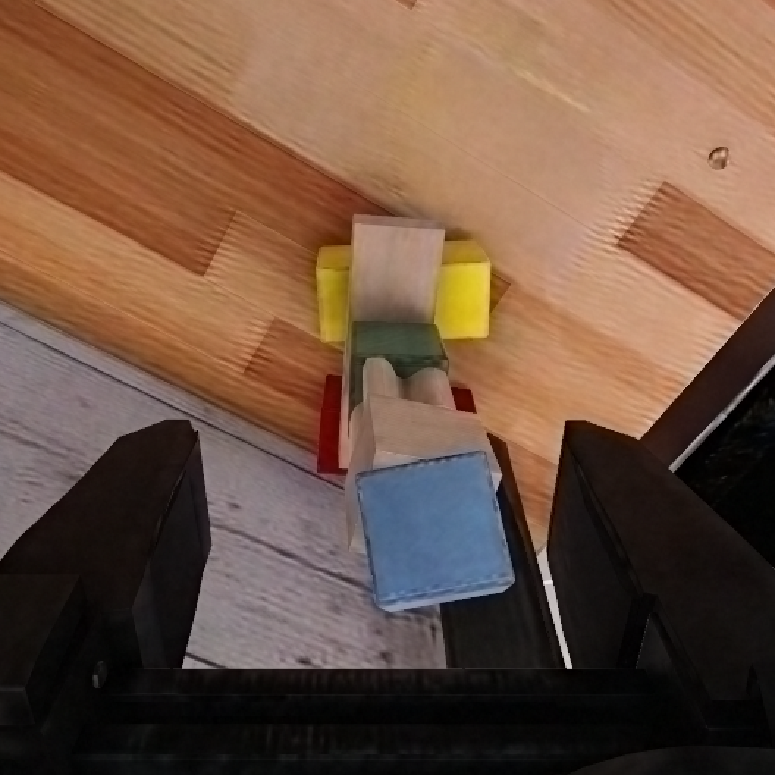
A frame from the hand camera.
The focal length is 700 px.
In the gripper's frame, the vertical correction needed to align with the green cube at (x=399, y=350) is 1 inch down.
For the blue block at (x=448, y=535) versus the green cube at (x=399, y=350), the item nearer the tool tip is the blue block.
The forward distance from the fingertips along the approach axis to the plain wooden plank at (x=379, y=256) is 5 inches.
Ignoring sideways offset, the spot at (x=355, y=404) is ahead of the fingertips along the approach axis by 4 inches.
